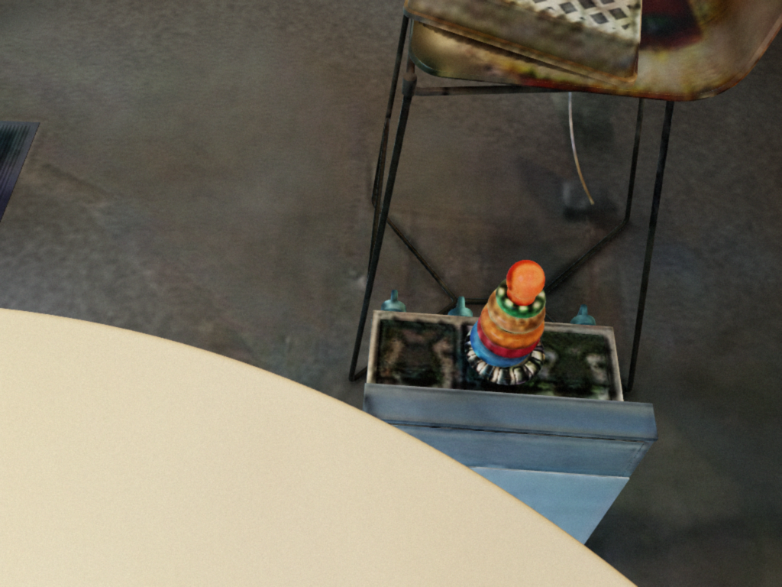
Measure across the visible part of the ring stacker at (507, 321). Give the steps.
Real span: about 9.3 cm
Edge pixels: (476, 321), (544, 323)
Span in pixels = sqrt((544 - 476)^2 + (323 - 321)^2) = 68 px
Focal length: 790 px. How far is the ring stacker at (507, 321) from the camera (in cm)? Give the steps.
Depth = focal length * real span / span in pixels = 790 * 9.3 / 68 = 108.0 cm
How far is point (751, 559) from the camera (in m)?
1.37
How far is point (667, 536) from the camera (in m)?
1.39
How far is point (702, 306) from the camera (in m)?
1.71
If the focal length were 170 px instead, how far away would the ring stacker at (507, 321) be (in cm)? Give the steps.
Depth = focal length * real span / span in pixels = 170 * 9.3 / 68 = 23.3 cm
